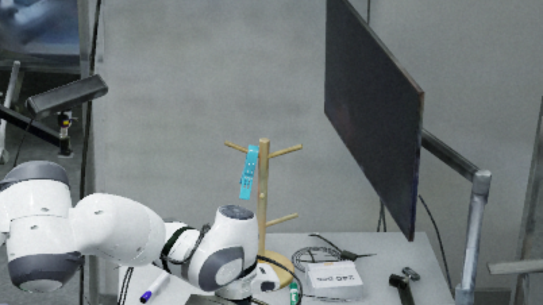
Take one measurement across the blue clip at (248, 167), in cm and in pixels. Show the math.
Actual size ≈ 12.3 cm
Edges: (242, 199), (253, 145)
Apparent size = √((253 − 242)² + (199 − 145)²) = 55 px
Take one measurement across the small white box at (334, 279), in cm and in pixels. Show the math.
Actual size ≈ 12.3 cm
Edges: (306, 282), (360, 278)
Apparent size = √((360 − 306)² + (282 − 278)²) = 54 px
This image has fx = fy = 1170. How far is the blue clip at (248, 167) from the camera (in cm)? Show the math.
Distance = focal length × actual size ÷ apparent size = 1170 × 12.3 ÷ 55 = 261.7 cm
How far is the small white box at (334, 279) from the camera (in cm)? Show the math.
Distance = focal length × actual size ÷ apparent size = 1170 × 12.3 ÷ 54 = 266.5 cm
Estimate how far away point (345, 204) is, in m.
3.515
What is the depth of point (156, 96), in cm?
331.9
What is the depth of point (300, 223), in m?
3.539
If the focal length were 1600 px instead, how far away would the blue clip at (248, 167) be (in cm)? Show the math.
Distance = focal length × actual size ÷ apparent size = 1600 × 12.3 ÷ 55 = 357.8 cm
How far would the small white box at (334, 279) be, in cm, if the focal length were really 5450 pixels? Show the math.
Distance = focal length × actual size ÷ apparent size = 5450 × 12.3 ÷ 54 = 1241.4 cm
